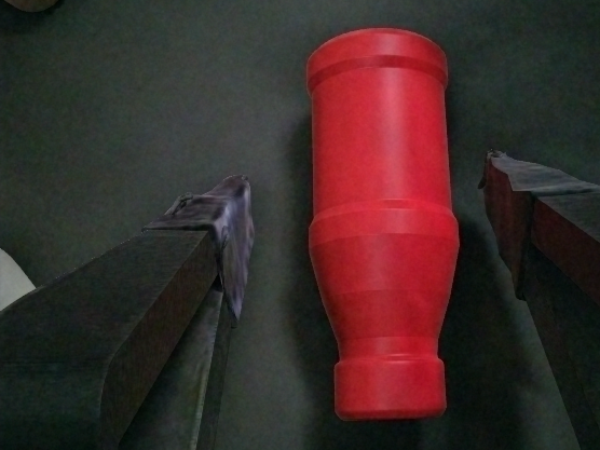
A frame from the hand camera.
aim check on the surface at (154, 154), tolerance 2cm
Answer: No.
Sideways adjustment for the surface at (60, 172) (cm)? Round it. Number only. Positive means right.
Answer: -7
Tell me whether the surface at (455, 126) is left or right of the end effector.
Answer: right
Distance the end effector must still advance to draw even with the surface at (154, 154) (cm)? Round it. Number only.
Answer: 2
